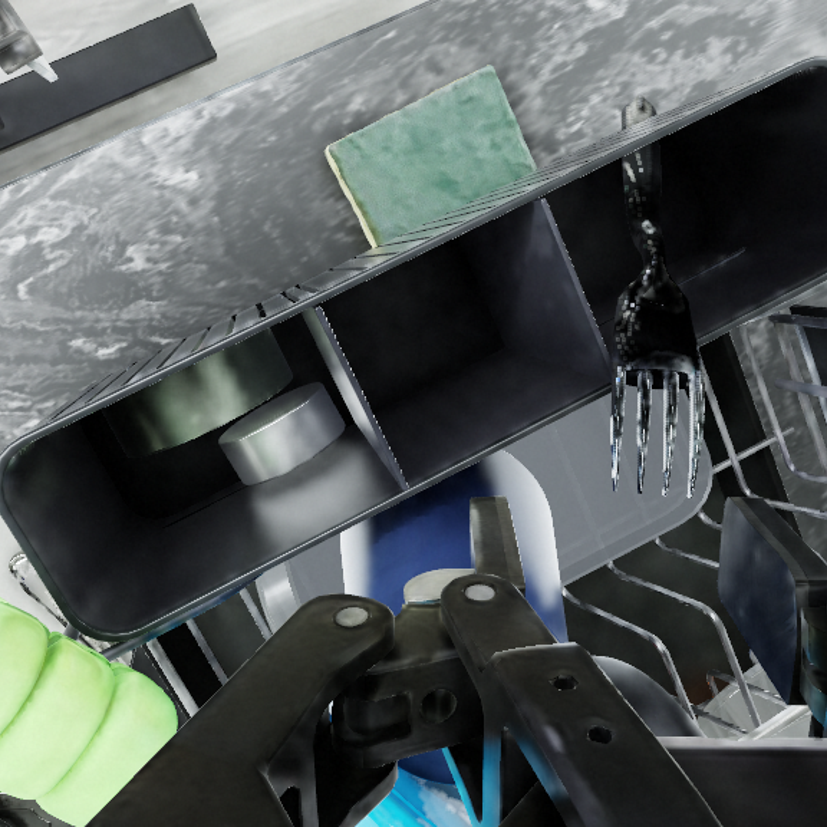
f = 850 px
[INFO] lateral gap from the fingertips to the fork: Right: 22 mm
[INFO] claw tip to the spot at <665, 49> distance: 303 mm
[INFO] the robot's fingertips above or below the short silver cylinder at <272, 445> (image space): Below
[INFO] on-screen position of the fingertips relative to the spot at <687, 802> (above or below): Above
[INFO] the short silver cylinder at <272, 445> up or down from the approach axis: Down
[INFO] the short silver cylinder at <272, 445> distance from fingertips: 144 mm
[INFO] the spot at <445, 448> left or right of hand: Left
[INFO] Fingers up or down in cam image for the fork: Up
